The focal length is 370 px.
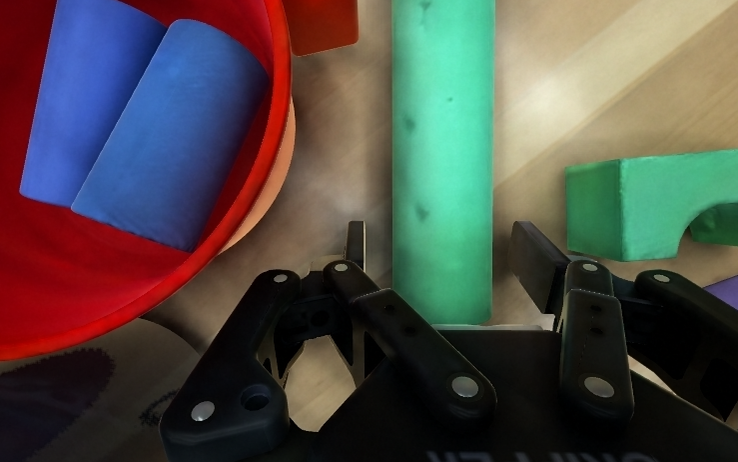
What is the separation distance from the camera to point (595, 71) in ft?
0.55

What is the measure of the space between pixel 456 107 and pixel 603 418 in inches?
4.00

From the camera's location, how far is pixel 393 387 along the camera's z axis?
0.08 m

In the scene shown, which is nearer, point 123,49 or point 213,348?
point 213,348

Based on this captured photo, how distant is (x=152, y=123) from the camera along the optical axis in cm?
11.9

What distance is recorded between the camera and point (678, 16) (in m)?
0.17

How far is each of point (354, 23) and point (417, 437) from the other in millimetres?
122

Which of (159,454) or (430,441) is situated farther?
(159,454)

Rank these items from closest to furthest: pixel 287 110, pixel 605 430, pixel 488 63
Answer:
pixel 605 430 → pixel 287 110 → pixel 488 63

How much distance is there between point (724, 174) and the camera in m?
0.13

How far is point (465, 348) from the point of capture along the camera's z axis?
0.292ft

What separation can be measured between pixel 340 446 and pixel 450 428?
0.02 m

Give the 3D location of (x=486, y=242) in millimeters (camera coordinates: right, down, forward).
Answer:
(44, 4, 141)

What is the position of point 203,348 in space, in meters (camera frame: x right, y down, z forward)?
(-0.077, 0.055, 0.174)

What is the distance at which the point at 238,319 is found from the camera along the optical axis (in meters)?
0.09

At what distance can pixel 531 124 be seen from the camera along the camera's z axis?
169 mm
